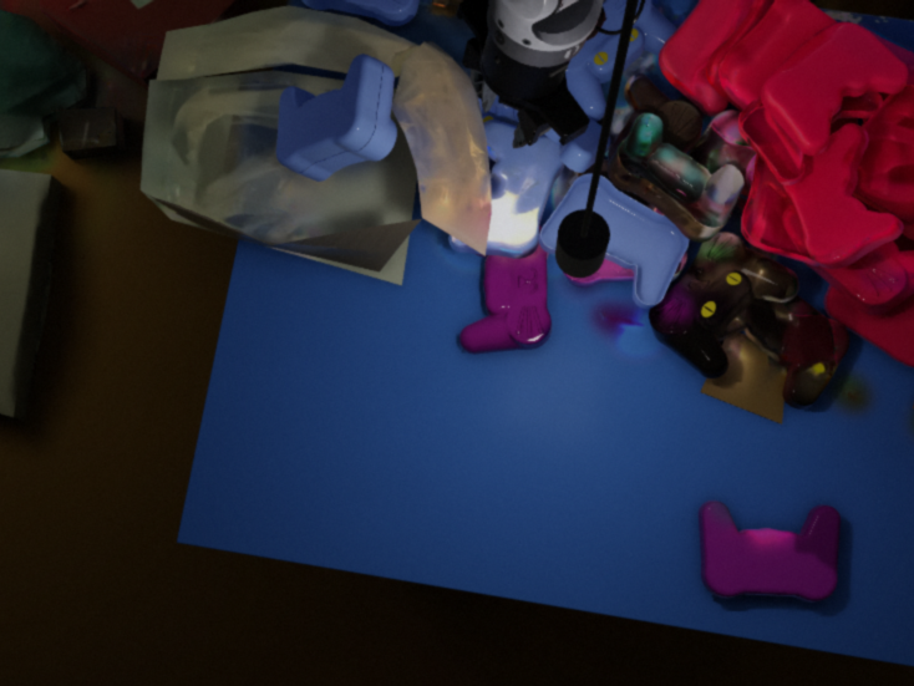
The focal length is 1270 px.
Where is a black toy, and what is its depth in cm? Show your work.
Position in the image: (694, 328)
Opposite edges: (679, 356), (761, 254)
Size in the image = √((761 - 679)² + (356 - 254)²) = 131 px
True size ≈ 11.9 cm
Distance from the camera = focal length × true size / size in the image = 1270 × 11.9 / 131 = 115.4 cm
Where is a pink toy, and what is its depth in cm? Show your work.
Position in the image: (808, 79)
Opposite edges: (779, 123), (882, 43)
Size in the image = √((882 - 779)² + (123 - 43)²) = 130 px
True size ≈ 11.7 cm
Distance from the camera = focal length × true size / size in the image = 1270 × 11.7 / 130 = 114.3 cm
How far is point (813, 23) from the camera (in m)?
1.164
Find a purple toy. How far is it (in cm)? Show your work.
Position in the image: (737, 559)
Opposite edges: (699, 549), (837, 554)
Size in the image = √((837 - 699)² + (554 - 549)²) = 138 px
True size ≈ 12.0 cm
Distance from the camera = focal length × true size / size in the image = 1270 × 12.0 / 138 = 110.4 cm
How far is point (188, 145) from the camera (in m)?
1.225
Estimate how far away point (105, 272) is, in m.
1.715
